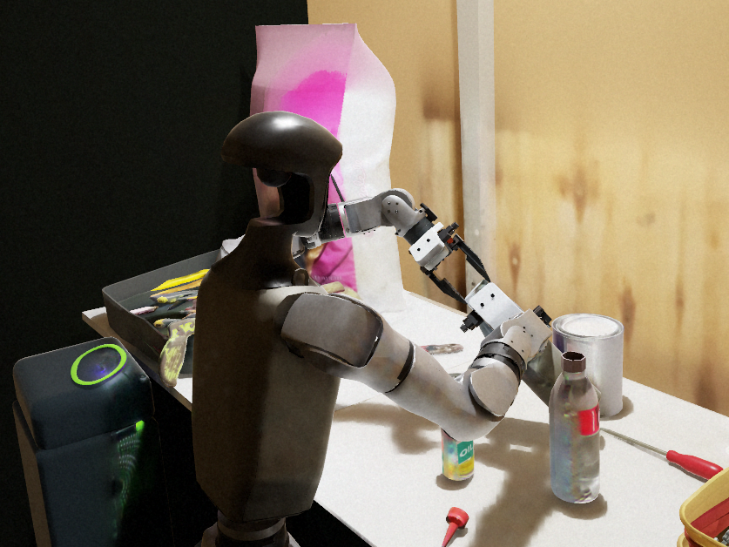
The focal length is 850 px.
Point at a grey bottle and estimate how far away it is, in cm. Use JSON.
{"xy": [569, 392], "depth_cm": 108.7}
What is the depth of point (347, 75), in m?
1.636
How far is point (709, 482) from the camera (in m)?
0.932
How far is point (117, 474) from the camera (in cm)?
154.9
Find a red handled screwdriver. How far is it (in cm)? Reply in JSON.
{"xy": [705, 469], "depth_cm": 113.4}
